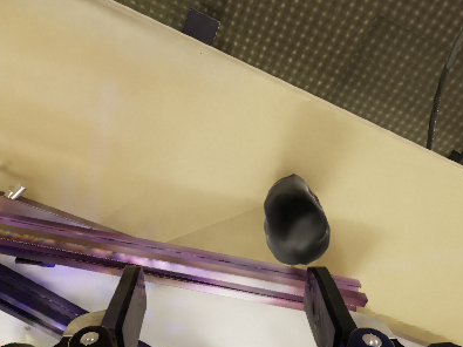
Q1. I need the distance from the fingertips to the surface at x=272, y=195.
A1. 3.3 inches

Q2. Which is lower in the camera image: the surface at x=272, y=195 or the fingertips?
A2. the fingertips

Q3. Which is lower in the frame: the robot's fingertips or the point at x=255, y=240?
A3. the robot's fingertips

